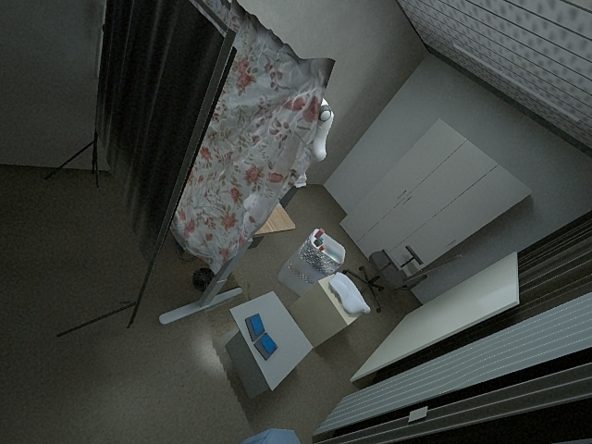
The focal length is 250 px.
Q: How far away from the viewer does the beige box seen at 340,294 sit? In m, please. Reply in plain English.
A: The camera's distance to the beige box seen at 340,294 comes out to 1.97 m.
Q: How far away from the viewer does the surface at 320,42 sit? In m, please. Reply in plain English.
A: The camera's distance to the surface at 320,42 comes out to 2.36 m.
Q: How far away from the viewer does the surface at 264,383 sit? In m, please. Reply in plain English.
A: The camera's distance to the surface at 264,383 comes out to 1.50 m.
